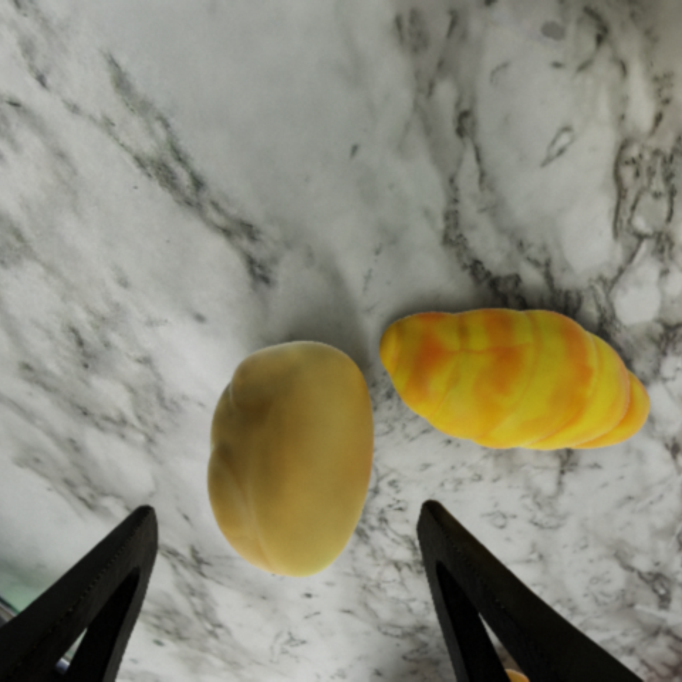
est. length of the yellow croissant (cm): 11
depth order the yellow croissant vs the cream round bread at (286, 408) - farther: yellow croissant
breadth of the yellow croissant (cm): 6
